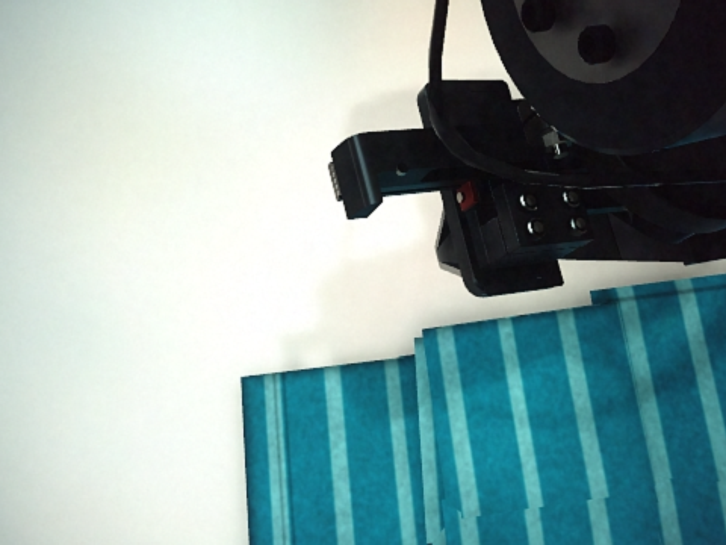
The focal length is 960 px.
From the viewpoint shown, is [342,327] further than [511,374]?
Yes

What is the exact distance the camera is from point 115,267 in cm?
45.0

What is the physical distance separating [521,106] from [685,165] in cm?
4.0

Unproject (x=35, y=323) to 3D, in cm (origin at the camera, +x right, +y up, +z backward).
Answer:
(-14.9, -2.3, -44.5)

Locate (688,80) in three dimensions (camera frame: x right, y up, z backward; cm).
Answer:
(4.2, 2.5, -12.2)

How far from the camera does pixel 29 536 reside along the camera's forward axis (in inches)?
16.32

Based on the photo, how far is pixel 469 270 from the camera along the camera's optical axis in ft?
0.799

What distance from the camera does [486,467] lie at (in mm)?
388

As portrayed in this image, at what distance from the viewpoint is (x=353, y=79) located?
467 millimetres

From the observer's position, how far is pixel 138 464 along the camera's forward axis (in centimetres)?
41.9

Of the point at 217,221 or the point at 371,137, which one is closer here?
the point at 371,137

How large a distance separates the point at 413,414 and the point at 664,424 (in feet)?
0.342

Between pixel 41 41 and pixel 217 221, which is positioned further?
pixel 41 41

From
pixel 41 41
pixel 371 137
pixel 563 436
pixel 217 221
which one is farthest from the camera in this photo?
pixel 41 41

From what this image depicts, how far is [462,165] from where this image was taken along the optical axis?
224mm

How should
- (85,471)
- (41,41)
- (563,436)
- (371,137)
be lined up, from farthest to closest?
1. (41,41)
2. (85,471)
3. (563,436)
4. (371,137)

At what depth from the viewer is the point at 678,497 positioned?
1.240 ft

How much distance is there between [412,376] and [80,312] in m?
0.156

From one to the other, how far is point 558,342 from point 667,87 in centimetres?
28.4

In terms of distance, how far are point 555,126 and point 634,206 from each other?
8.6cm

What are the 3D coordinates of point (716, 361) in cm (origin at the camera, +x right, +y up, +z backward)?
(14.8, -3.7, -39.4)

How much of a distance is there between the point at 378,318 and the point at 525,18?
290 mm

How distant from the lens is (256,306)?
1.429ft
